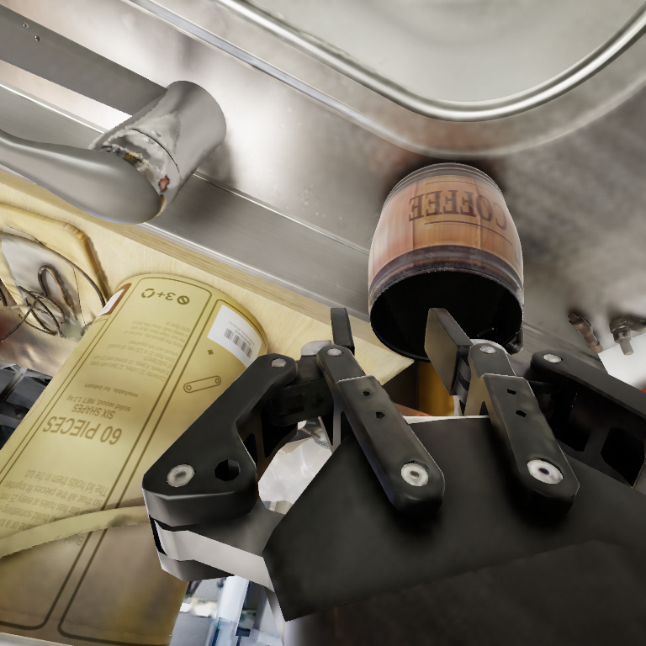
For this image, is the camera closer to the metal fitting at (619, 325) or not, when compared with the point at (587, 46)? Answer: No.
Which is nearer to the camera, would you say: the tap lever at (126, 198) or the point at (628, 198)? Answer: tap lever at (126, 198)
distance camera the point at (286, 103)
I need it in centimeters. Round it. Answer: 24
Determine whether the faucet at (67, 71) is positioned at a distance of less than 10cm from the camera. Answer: No.
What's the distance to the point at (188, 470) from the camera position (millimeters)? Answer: 79
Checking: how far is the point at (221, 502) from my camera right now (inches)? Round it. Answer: 3
